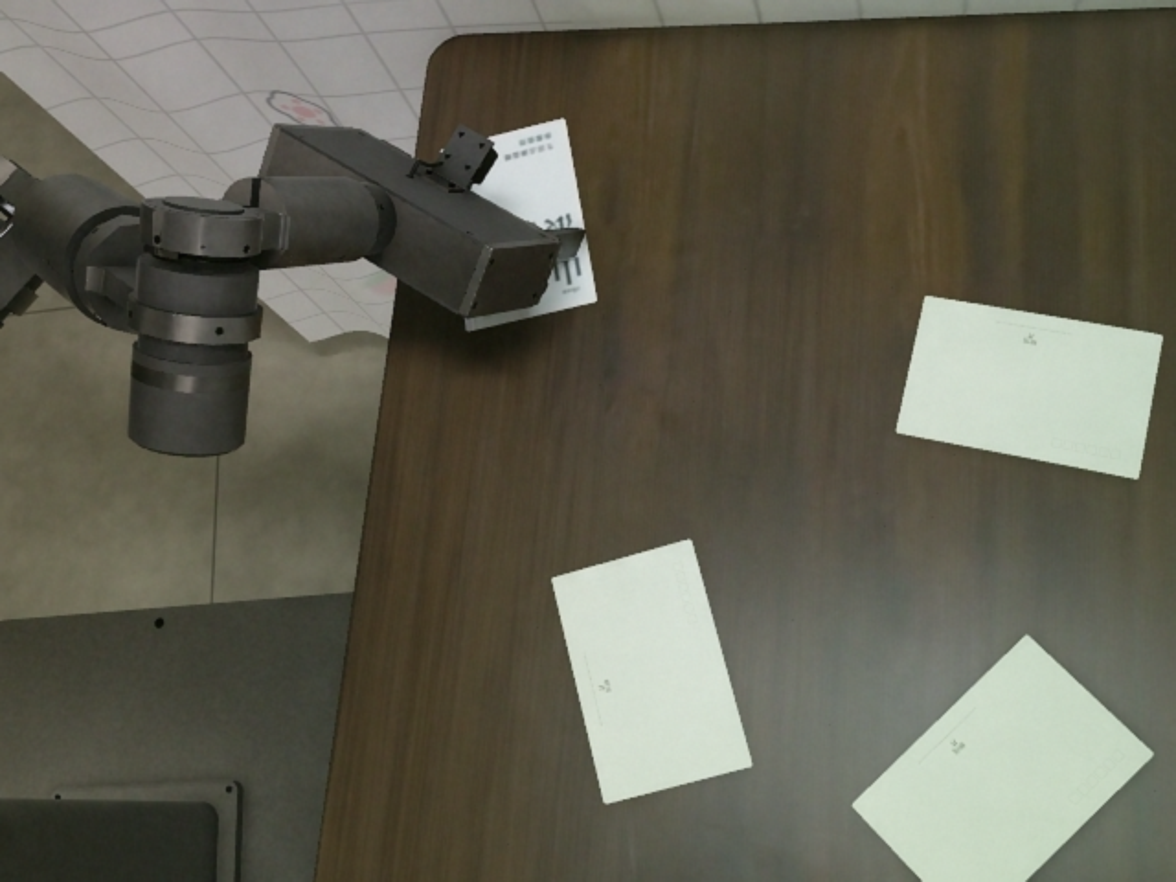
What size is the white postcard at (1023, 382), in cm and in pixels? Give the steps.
Physical size ≈ 14.3 cm
Edges: (911, 361), (1150, 407)
Size in the image = √((1150 - 911)² + (407 - 361)²) = 243 px
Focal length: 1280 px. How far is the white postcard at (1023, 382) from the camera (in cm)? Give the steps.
Depth = focal length × physical size / size in the image = 1280 × 14.3 / 243 = 75.3 cm
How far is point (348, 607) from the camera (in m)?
1.179
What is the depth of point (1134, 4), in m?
0.842
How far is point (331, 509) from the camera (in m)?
1.672
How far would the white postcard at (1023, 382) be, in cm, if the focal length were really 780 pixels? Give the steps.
Depth = focal length × physical size / size in the image = 780 × 14.3 / 243 = 45.9 cm
